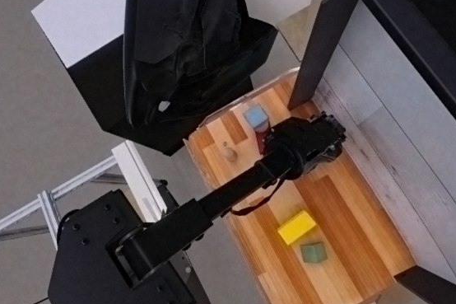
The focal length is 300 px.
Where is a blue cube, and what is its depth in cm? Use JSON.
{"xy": [255, 123], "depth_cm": 46.8}
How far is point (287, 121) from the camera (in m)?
0.340
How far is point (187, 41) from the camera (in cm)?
63.2
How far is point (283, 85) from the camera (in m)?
0.592
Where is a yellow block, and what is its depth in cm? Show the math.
Pixel: (299, 226)
Endpoints: (282, 237), (311, 216)
Apparent span = sqrt((311 - 282)^2 + (237 - 216)^2) = 36 px
True span: about 6.0 cm
Distance from the camera = focal length * true span / apparent span = 300 * 6.0 / 36 = 50.0 cm
